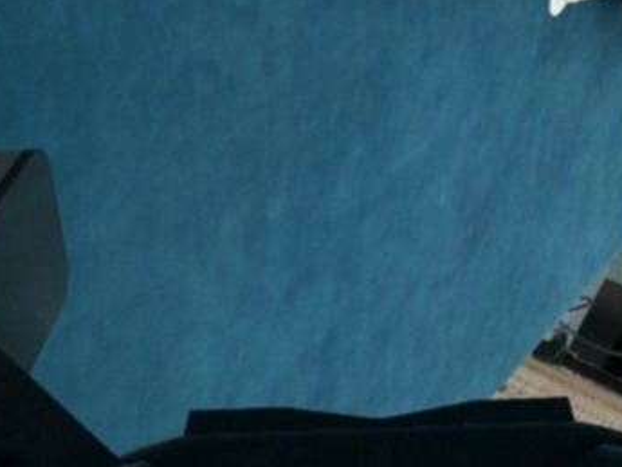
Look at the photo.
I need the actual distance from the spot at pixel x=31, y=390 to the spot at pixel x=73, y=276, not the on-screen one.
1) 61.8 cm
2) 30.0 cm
2
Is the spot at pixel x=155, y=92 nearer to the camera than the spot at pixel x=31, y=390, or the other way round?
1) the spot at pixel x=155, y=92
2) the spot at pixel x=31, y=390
2
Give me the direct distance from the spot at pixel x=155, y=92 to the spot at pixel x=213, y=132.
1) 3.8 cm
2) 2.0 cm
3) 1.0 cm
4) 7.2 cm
1
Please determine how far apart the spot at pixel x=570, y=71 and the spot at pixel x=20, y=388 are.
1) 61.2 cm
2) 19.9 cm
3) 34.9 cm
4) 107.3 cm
1
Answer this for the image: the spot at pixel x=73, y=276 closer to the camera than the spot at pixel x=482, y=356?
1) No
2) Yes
2
